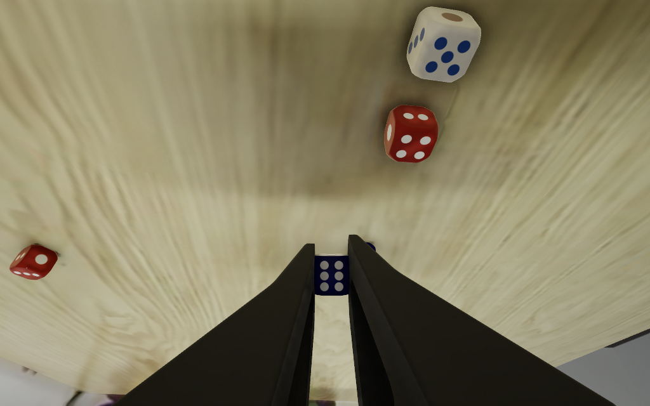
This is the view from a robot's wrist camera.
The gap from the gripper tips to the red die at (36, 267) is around 16.6 centimeters.
